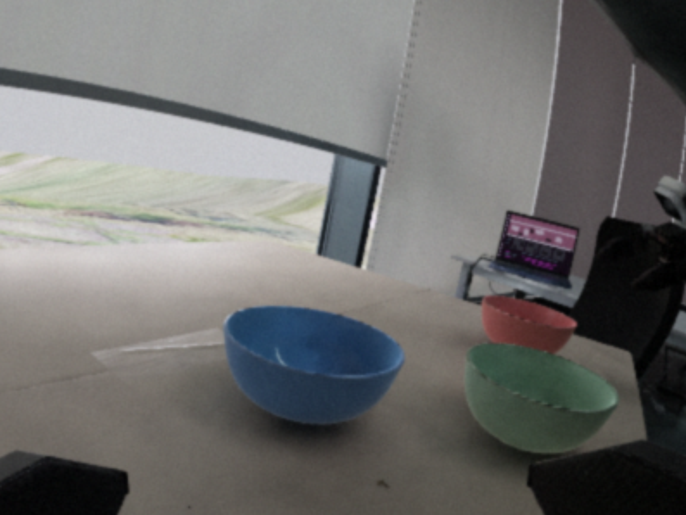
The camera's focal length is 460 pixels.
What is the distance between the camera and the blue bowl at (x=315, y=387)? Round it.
27 cm.
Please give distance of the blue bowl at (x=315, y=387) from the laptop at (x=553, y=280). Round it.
165 cm.
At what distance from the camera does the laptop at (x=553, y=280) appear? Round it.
168 cm.
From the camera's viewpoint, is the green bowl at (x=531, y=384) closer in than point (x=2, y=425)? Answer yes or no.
No.
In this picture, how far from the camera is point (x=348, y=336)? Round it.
38 cm.
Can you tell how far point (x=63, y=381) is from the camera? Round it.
28 cm.
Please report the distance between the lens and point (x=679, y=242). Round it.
44 cm.
